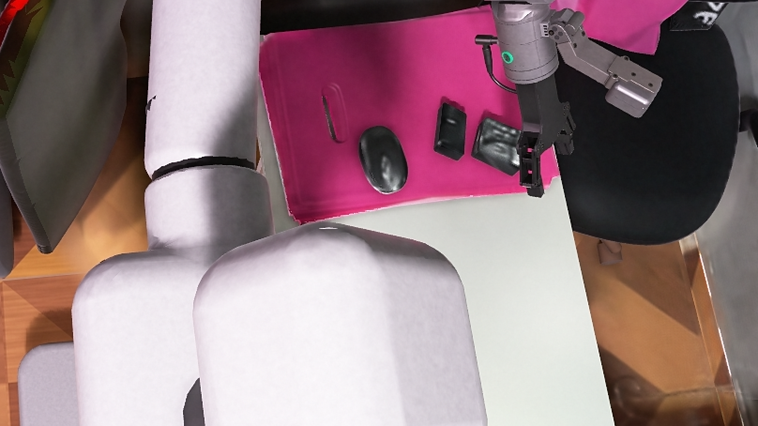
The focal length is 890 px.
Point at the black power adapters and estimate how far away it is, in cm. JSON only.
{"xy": [486, 147], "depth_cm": 120.5}
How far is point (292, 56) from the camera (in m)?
1.234
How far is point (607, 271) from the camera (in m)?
2.071
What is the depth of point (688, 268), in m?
2.081
